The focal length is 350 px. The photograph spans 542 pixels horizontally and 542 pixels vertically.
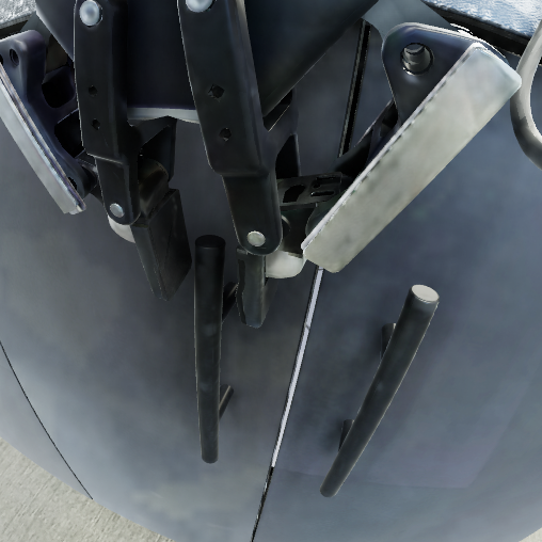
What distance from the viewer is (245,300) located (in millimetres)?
112

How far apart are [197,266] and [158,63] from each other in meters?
0.08

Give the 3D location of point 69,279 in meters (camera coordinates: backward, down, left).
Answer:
(-0.206, 0.006, 0.134)

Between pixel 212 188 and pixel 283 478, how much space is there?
0.761ft

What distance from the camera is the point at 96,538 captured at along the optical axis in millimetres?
523

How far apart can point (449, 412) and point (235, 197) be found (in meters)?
0.17

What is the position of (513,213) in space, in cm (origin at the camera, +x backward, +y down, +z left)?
(-11.6, -2.3, -9.7)

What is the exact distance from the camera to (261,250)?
0.09 m

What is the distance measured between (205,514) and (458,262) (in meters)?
0.41

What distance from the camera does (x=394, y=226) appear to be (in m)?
0.13

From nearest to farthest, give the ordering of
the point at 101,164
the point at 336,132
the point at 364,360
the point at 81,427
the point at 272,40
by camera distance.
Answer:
the point at 272,40, the point at 101,164, the point at 336,132, the point at 364,360, the point at 81,427

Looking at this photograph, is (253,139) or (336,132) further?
(336,132)

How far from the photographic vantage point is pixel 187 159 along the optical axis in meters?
0.14

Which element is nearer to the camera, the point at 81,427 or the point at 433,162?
the point at 433,162

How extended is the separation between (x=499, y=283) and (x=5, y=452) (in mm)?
1023

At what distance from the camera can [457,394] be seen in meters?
0.17

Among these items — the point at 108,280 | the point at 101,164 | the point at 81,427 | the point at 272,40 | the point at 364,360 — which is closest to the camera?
the point at 272,40

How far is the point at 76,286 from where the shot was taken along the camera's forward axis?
208mm

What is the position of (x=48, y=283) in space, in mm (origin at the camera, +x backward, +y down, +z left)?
(-217, 9, 160)

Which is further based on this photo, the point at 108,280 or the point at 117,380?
the point at 117,380

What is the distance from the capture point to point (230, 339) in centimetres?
18.8

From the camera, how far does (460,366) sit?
156mm

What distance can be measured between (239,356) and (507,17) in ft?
0.66
